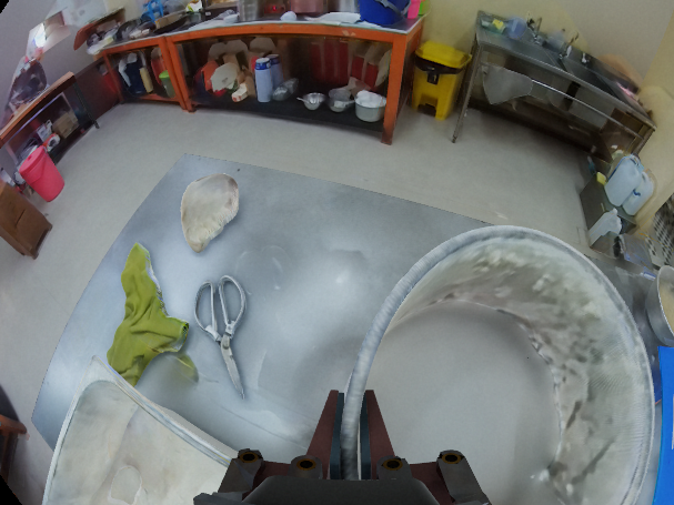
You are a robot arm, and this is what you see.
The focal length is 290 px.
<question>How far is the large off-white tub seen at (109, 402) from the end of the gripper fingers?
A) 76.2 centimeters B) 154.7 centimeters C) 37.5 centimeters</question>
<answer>C</answer>
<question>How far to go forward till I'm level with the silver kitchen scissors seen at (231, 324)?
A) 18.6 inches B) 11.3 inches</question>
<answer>B</answer>
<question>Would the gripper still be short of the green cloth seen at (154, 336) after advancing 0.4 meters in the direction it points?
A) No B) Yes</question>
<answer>A</answer>
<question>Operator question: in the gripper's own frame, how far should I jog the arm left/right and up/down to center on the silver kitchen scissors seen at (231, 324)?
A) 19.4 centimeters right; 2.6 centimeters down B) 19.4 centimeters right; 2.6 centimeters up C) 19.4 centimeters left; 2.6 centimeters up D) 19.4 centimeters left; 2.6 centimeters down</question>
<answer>D</answer>
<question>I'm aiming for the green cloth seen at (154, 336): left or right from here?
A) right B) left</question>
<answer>B</answer>
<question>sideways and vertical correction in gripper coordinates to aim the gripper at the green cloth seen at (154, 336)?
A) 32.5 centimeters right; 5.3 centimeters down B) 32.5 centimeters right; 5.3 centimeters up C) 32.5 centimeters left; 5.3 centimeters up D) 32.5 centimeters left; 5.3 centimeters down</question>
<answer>D</answer>
